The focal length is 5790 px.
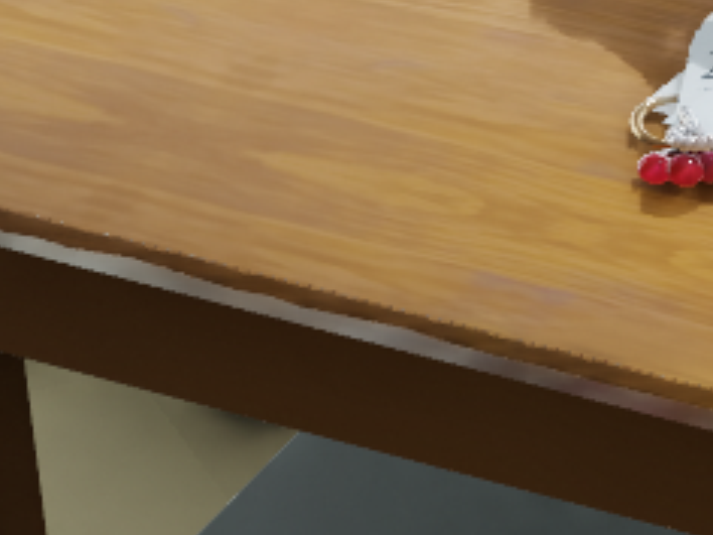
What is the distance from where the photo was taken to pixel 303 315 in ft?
8.31

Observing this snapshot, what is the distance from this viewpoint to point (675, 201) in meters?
2.56

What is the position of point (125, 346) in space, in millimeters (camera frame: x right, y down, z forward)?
(-106, 36, 2651)

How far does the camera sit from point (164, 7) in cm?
273.7

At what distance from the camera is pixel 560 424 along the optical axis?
2.54m

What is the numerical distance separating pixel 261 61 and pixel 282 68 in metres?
0.01

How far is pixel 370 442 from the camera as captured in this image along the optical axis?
2602 mm

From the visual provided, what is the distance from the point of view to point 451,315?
2493 millimetres

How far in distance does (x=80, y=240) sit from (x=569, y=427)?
236mm

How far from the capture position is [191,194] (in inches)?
102.09

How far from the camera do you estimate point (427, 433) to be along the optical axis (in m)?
2.58

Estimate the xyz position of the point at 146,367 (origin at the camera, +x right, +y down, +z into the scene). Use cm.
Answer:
(-9.6, 4.6, 265.1)

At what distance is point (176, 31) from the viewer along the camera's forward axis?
8.913ft

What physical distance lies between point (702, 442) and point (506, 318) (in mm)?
101

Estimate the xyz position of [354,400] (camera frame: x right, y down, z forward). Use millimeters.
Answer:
(-1, 60, 2594)
